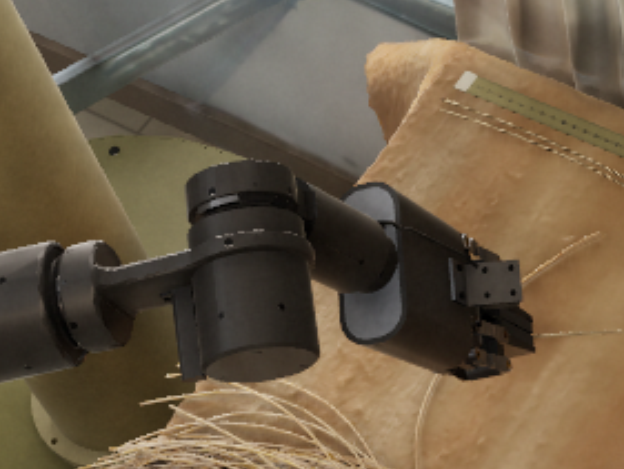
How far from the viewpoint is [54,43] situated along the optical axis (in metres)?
2.524

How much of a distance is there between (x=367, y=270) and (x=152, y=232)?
935mm

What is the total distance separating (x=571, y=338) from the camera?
1324 millimetres

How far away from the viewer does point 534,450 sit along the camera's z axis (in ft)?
4.201

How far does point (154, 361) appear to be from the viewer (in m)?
1.696

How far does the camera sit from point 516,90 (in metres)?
1.467

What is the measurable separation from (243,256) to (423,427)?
44.8 cm

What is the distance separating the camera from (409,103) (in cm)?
155.2

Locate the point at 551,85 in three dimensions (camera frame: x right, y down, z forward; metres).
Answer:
(0.195, -0.121, 1.461)

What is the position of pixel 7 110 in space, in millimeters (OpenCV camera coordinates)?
(-229, -94, 1393)

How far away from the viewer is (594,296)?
1340 mm

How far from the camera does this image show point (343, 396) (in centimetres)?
134.2

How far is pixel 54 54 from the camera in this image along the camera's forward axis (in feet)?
8.290

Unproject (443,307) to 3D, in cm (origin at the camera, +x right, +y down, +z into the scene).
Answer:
(7.8, 4.4, 108.2)
